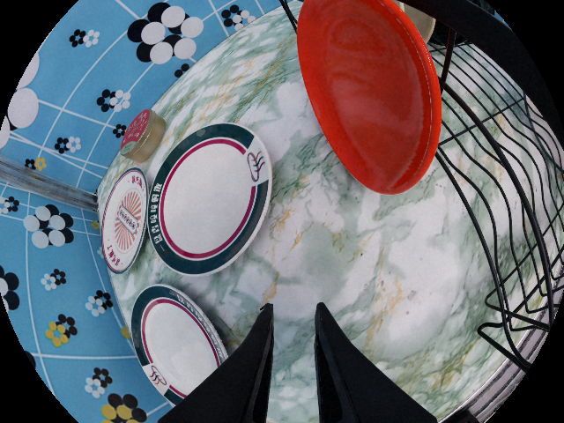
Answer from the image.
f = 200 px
the surface at (x=172, y=123) distance (gripper tips) - 347 mm
TCP lateral offset to the white plate at (x=230, y=199) - left 64 mm
claw alignment to the surface at (x=266, y=144) - left 30 mm, then up 66 mm
axial distance tip to the white plate at (x=230, y=199) - 123 mm
alignment offset from the tool axis to the surface at (x=332, y=134) - right 37 mm, then up 80 mm
fingertips to the surface at (x=332, y=134) along approach axis - 132 mm
